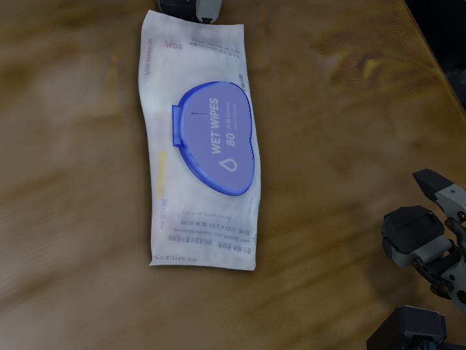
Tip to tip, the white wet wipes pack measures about 9.3 inches.
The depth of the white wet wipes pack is 24.8 inches.
